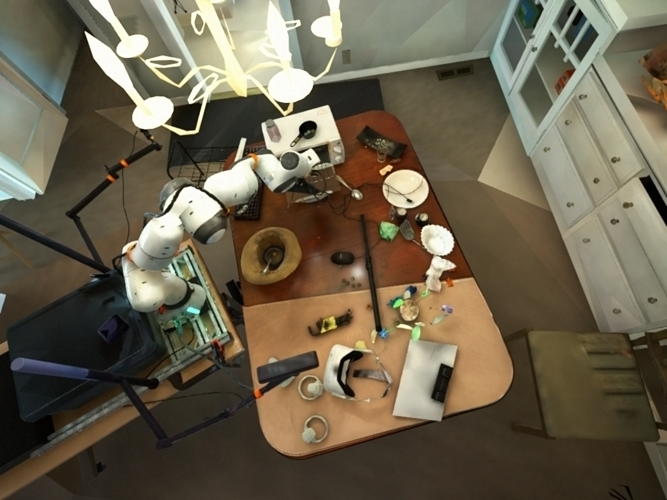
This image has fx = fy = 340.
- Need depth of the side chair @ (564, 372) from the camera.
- About 5.3 feet from the camera.
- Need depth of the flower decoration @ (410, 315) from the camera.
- About 4.6 feet from the camera.
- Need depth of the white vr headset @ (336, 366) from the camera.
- About 4.3 feet from the camera.
